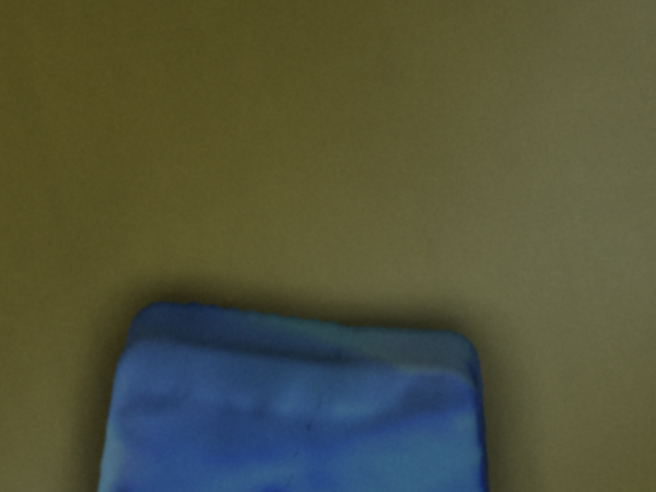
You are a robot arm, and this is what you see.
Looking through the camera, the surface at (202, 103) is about 27 cm away.
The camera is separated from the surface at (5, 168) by 26 cm.
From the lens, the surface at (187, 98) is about 27 cm away.
